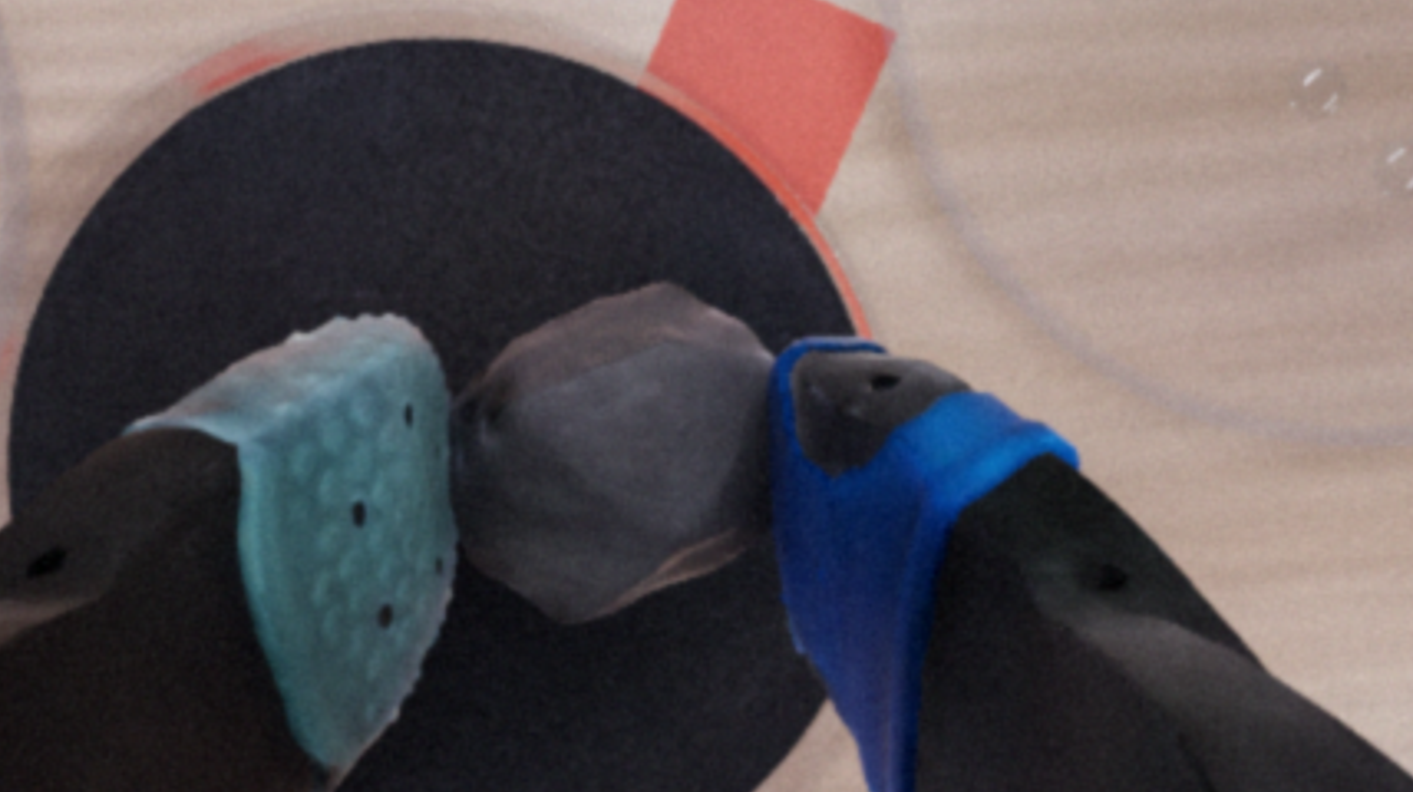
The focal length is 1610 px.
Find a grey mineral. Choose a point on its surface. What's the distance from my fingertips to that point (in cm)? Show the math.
Where the fingertips would meet: at (616, 384), depth: about 11.9 cm
Grey mineral: at (589, 509), depth: about 11.0 cm
Forward = object depth - fingertip depth = 11.0 - 11.9 = -0.9 cm
Right of the fingertips: about -0.1 cm
Down from the fingertips: about 0.9 cm
Straight-line distance = sqrt(forward^2 + right^2 + down^2) = sqrt((-0.9)^2 + (-0.1)^2 + 0.9^2) = 1.3 cm
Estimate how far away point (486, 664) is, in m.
0.16
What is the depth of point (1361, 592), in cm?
15.9
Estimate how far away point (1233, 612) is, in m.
0.16
